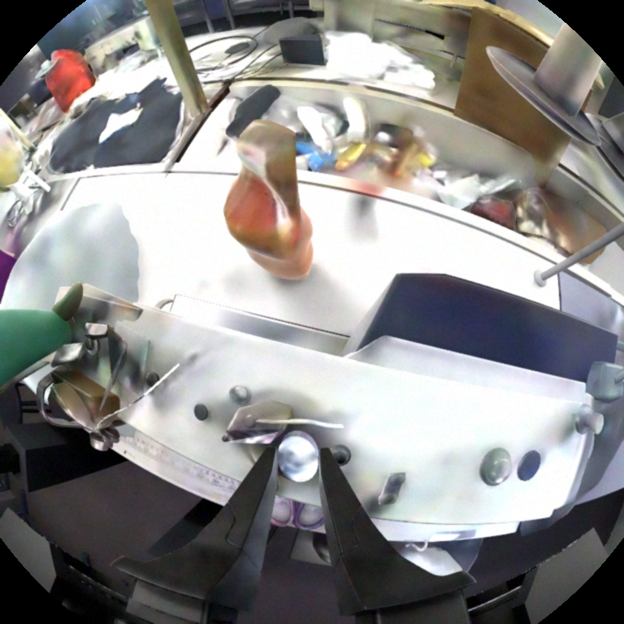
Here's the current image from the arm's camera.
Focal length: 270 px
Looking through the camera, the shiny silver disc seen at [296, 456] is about 4 inches away.
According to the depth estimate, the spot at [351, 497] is 3 inches from the camera.
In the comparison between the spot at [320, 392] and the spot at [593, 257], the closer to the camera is the spot at [320, 392].
